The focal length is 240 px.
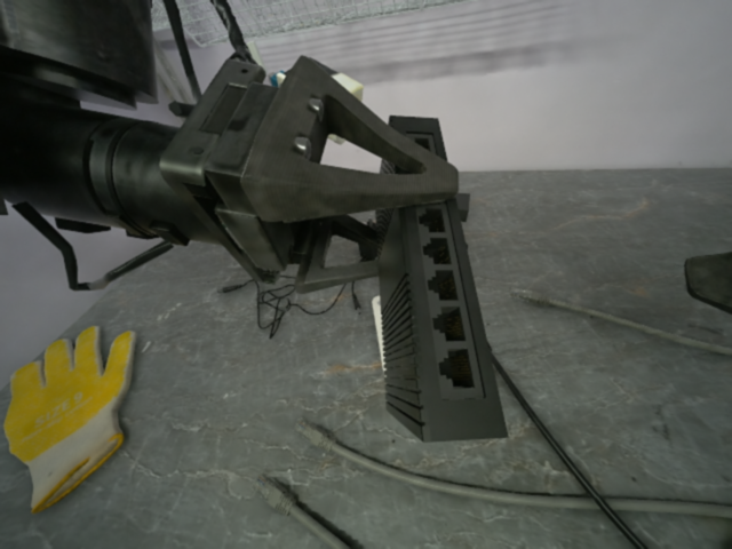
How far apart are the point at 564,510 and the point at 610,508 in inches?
1.16

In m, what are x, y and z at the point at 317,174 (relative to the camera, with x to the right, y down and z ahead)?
(-0.016, -0.033, 0.078)

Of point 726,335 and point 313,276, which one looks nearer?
point 313,276

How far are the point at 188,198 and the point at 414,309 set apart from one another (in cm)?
8.9

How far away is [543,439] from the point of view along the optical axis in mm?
213

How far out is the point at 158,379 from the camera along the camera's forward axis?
0.976ft

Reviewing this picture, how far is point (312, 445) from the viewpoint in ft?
0.761

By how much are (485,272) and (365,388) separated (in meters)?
0.227

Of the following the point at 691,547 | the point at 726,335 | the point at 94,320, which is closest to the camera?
the point at 691,547

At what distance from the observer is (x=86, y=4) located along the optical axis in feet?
0.308

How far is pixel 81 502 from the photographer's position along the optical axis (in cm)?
22.7

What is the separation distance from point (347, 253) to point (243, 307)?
7.07 inches

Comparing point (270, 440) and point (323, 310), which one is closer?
point (270, 440)

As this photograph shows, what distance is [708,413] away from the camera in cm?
21.1

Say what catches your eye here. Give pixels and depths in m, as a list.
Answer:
- yellow work glove (57, 420): 0.270 m
- grey network cable (516, 294): 0.302 m
- black network cable (581, 478): 0.182 m
- black flat box (432, 351): 0.077 m

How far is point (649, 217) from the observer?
1.207 ft

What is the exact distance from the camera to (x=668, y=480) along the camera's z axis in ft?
0.616

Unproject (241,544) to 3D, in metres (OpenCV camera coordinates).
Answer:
(-0.102, 0.222, 0.194)
